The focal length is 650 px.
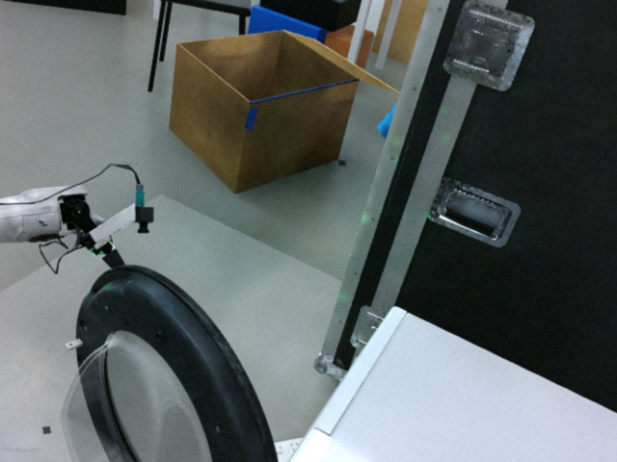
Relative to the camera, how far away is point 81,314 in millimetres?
1025

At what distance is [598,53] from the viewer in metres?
1.033

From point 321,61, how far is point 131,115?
33.48 inches

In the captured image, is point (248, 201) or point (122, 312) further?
point (248, 201)

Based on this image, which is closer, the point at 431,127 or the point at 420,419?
the point at 420,419

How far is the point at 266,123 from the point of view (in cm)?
234.7

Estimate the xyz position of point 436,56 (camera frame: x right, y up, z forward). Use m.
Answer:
(0.222, 0.304, 1.137)

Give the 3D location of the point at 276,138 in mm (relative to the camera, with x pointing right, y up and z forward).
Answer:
(-121, 349, 2434)

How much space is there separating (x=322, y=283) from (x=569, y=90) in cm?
116.3

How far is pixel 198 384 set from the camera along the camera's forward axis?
0.822 metres

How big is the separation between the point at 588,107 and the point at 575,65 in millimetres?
72

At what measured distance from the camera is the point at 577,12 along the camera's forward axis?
3.342ft

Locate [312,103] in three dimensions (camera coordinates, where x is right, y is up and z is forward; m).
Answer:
(0.016, 0.489, 2.487)

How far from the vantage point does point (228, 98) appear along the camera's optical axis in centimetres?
232.7

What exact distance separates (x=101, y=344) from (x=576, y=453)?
70.0 cm

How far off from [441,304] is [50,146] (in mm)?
1722

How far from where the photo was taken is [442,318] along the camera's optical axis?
1.374 meters

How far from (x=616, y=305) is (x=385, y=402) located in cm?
79.7

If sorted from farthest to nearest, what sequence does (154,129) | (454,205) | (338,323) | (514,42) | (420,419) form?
(154,129) > (338,323) > (454,205) > (514,42) > (420,419)

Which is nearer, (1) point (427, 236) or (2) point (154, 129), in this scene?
(1) point (427, 236)

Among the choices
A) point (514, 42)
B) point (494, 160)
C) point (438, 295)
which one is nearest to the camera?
point (514, 42)

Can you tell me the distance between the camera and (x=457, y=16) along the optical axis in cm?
109.4

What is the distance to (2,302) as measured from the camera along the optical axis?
1736mm
